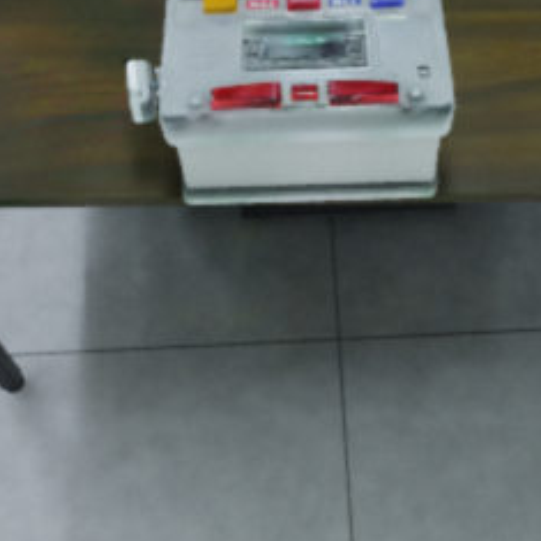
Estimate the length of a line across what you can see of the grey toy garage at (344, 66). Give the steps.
Actual span ≈ 23.8 cm
Edge pixels: (156, 75), (448, 62)
Apparent span = √((448 - 156)² + (75 - 62)²) = 292 px
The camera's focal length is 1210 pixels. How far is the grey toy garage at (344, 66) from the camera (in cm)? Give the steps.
Distance from the camera = focal length × actual span / apparent span = 1210 × 23.8 / 292 = 98.6 cm
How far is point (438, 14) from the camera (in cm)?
102.3
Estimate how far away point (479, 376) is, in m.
1.787
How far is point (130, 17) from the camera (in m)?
1.208
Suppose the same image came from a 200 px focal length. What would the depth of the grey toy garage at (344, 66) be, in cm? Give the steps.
Distance from the camera = focal length × actual span / apparent span = 200 × 23.8 / 292 = 16.3 cm
